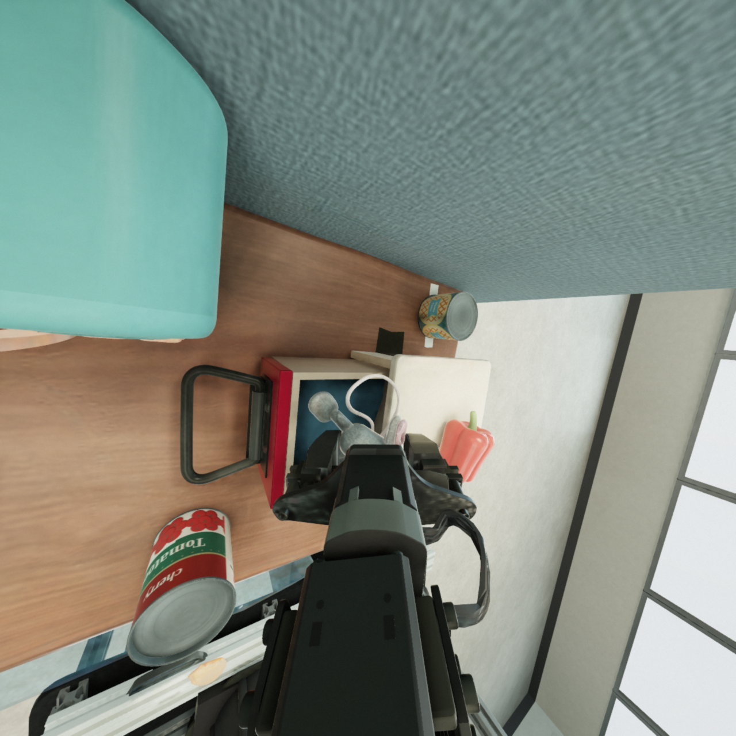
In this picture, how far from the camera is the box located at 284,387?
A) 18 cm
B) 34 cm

A) 18 cm

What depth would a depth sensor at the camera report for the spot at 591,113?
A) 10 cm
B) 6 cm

A) 10 cm

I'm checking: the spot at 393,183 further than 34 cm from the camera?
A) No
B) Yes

A) No

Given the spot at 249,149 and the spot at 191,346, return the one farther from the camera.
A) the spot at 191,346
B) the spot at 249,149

A) the spot at 191,346

